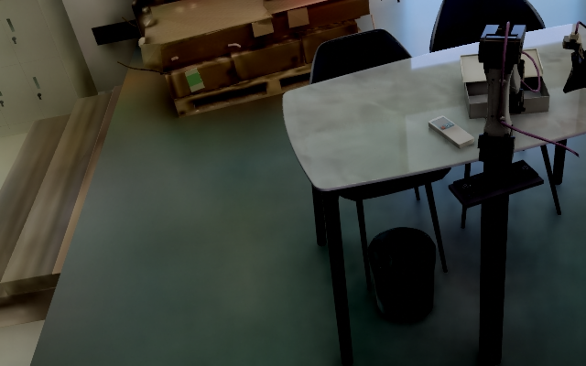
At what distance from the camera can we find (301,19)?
361.9cm

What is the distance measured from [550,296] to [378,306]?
0.624 meters

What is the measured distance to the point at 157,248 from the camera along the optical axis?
2.888 metres

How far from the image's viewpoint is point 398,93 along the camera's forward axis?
7.188ft

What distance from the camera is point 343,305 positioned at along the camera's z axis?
2.074m

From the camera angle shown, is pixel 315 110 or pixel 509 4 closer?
pixel 315 110

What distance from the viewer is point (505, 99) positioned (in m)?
1.539

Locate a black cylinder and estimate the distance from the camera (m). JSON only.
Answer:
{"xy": [404, 259], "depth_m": 2.417}

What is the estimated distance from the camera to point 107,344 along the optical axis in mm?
2476

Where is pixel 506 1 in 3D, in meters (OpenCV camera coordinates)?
(0.879, -0.747, 2.609)

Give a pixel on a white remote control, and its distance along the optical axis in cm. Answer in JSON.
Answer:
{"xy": [452, 136], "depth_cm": 189.7}

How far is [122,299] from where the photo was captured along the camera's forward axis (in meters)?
2.661

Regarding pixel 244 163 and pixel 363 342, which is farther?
pixel 244 163

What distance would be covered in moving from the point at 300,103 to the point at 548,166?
1.085 m

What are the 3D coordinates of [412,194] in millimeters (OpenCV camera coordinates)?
(547, 52, 2904)

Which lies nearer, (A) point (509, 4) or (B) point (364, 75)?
(B) point (364, 75)

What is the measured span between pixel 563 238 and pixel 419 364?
842 millimetres

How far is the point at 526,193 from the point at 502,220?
1131 mm

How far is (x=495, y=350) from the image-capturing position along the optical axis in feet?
6.828
